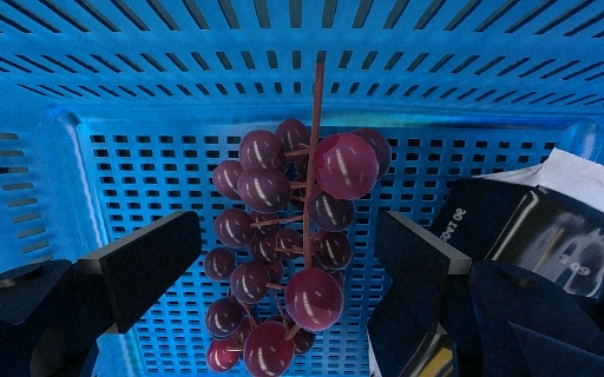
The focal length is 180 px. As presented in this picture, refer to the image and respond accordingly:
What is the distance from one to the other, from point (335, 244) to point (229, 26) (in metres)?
0.077

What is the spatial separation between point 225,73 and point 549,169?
11.9 cm

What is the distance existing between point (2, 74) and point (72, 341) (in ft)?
0.310

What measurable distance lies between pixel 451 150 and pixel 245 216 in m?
0.109

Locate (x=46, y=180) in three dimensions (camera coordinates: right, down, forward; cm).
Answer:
(-12.5, -0.4, 8.7)

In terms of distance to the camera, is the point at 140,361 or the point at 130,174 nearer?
the point at 130,174

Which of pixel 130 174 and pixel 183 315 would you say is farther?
pixel 183 315

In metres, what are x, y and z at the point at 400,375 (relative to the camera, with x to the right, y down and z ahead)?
(0.045, 0.085, 0.081)

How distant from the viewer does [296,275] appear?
0.065 m

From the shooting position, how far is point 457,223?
8.4cm

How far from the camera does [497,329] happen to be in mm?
23

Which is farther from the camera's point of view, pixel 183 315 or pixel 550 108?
pixel 183 315

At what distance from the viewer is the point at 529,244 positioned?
0.064 meters

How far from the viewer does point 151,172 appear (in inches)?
3.81

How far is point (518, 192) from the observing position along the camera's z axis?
0.065 metres

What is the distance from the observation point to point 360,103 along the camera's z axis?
81mm

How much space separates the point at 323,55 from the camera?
0.088m
